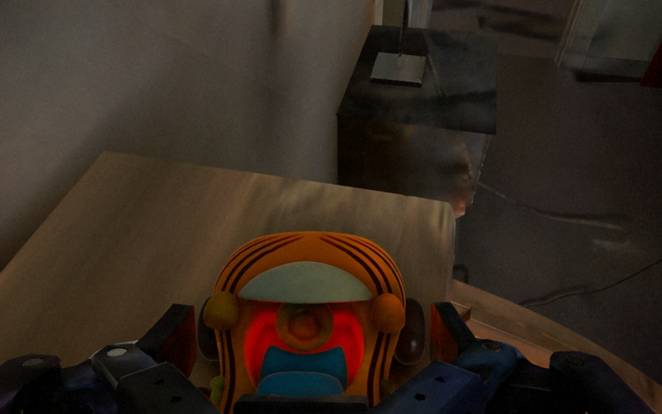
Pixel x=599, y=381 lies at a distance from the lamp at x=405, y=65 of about 1306 millimetres.
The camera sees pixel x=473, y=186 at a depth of 1351 millimetres.
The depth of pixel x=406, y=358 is 203 millimetres.
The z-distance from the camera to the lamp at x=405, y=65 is 1333 millimetres.
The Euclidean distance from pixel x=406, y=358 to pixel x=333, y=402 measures 104 millimetres.
